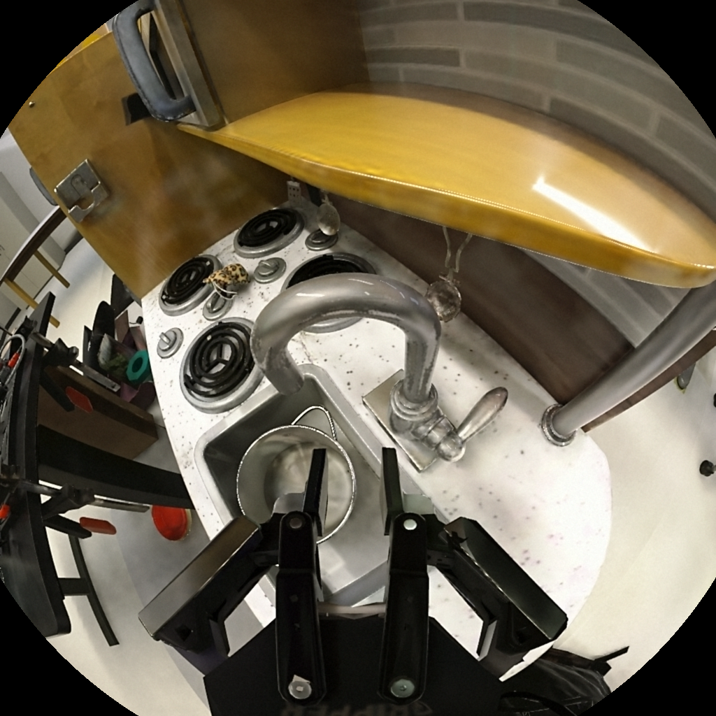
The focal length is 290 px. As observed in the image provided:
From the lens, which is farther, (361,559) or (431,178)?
(361,559)

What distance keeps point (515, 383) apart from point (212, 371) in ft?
1.159

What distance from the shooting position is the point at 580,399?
0.626 ft

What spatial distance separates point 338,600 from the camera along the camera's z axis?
0.729ft

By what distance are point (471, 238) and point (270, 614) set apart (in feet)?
1.344

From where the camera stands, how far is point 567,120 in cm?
8.2

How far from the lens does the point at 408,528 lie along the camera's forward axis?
0.086 m

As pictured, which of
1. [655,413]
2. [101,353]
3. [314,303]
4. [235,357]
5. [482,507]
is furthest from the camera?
[101,353]

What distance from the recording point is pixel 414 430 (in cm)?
22.1

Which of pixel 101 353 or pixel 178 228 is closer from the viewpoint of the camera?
pixel 178 228

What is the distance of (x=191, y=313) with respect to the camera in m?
0.399

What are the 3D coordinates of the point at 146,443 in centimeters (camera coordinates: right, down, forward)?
(-83.0, 33.6, 89.0)

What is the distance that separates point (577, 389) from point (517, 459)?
0.089 metres

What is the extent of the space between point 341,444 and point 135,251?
47.8 centimetres

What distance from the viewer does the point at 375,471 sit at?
1.013 feet

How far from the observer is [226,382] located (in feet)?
1.019

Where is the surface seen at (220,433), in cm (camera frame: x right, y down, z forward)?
(-15.5, 8.5, 29.4)

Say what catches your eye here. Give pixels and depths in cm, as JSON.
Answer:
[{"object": "faucet", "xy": [277, 314], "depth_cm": 11.5}, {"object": "leopard print plush", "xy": [225, 275], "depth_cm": 36.1}, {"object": "tap lever", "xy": [490, 410], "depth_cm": 20.9}, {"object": "microwave door", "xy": [184, 98], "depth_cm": 11.5}, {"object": "hanging utensil", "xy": [446, 291], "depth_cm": 24.5}]
